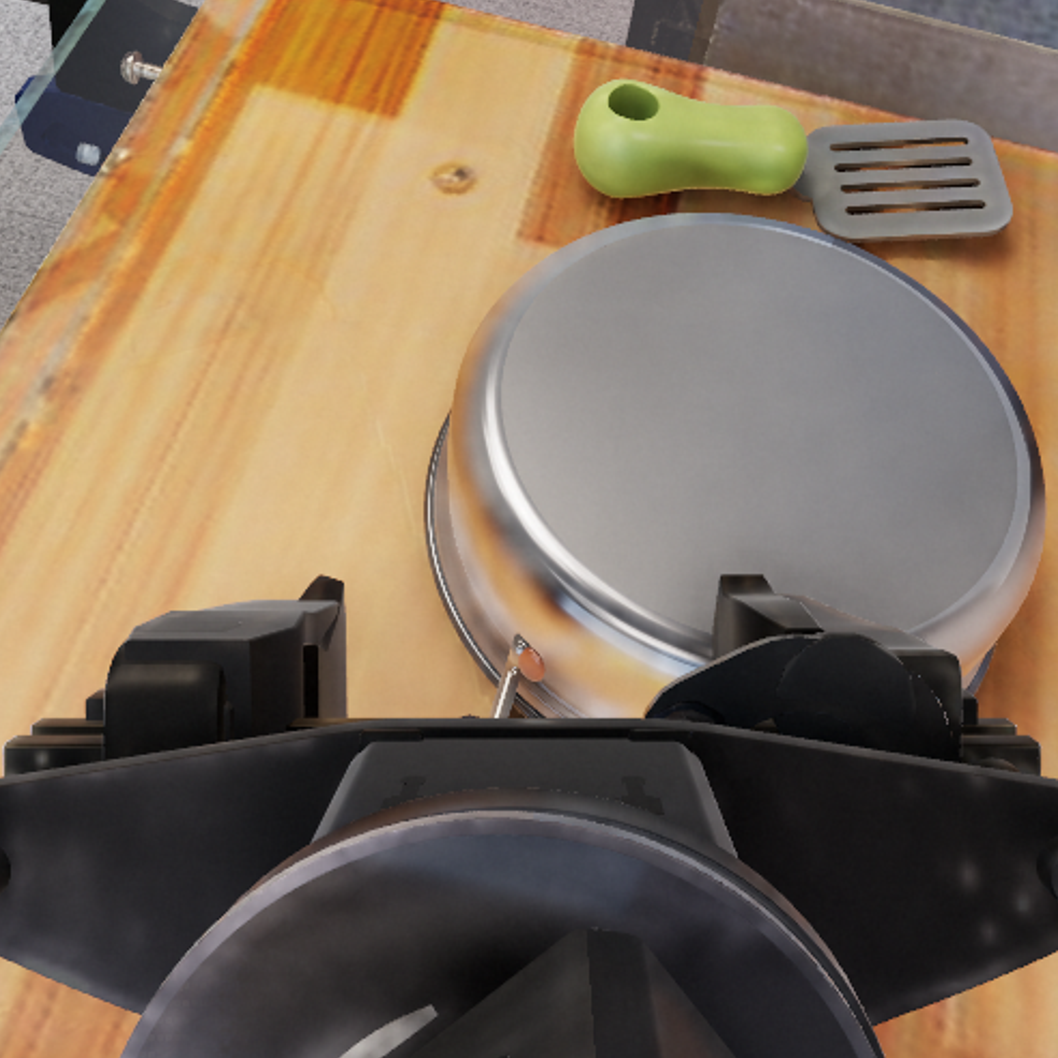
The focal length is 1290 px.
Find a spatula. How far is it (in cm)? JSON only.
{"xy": [624, 158], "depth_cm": 25.1}
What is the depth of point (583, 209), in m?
0.261
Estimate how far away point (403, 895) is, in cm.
6.1
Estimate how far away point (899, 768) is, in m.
0.105
